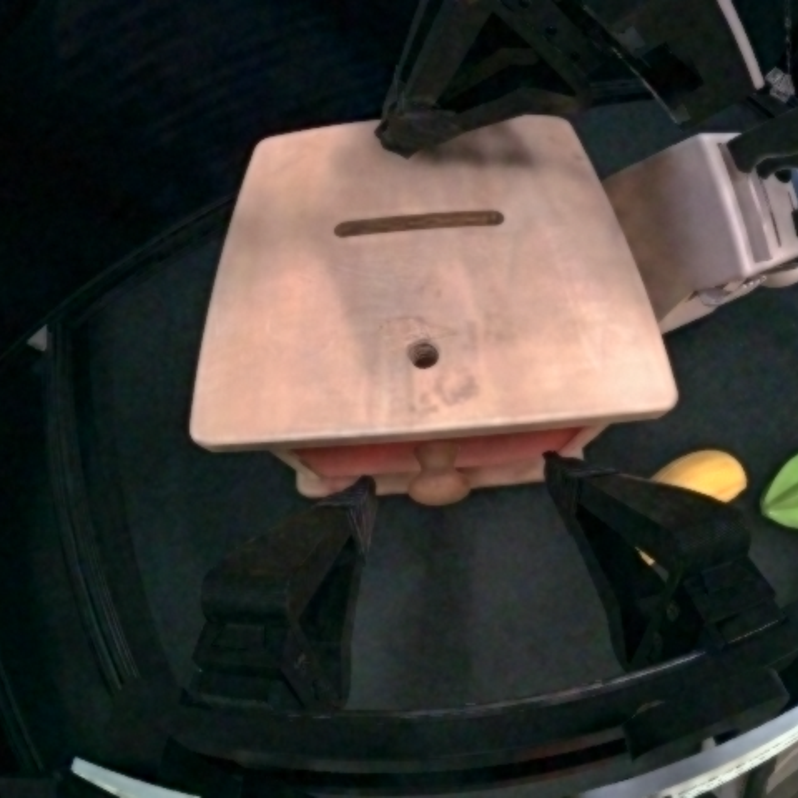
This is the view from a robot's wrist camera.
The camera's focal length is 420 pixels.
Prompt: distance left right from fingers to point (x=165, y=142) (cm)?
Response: From here, 18.8 cm to the left.

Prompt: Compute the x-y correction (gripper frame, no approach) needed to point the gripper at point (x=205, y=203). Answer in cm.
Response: The alignment correction needed for point (x=205, y=203) in the end effector's frame is 18.4 cm to the left and 10.2 cm up.

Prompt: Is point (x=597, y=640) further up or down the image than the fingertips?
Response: Point (x=597, y=640) is further down in the image.

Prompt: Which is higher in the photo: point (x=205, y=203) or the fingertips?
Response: Point (x=205, y=203) is higher in the photo.

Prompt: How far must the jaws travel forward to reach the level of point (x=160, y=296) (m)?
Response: Point (x=160, y=296): 0.163 m.

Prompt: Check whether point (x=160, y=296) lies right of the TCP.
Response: No

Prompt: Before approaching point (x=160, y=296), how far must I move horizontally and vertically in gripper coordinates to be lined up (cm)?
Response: Move 21.0 cm to the left and 3.7 cm up.

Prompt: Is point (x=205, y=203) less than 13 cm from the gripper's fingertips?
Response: No

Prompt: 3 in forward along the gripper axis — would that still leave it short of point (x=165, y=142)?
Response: Yes

